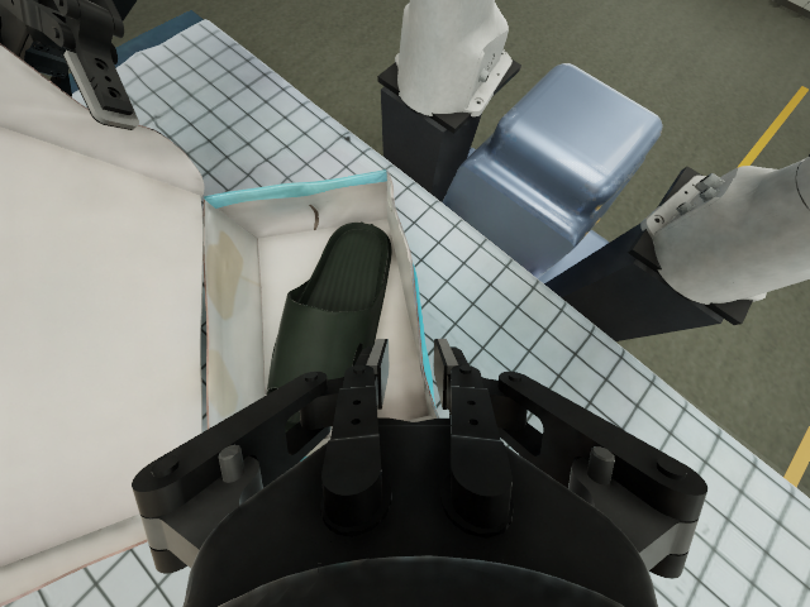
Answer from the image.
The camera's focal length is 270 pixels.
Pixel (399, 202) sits 313 mm from the gripper's fingertips.
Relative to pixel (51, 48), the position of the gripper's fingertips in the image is lower.
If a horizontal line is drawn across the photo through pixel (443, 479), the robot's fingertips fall above it.
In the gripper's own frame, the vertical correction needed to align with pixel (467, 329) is 51 mm down.
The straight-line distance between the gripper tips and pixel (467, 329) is 221 mm.
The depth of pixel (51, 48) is 179 mm.
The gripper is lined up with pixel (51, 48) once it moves 240 mm left and 189 mm up.
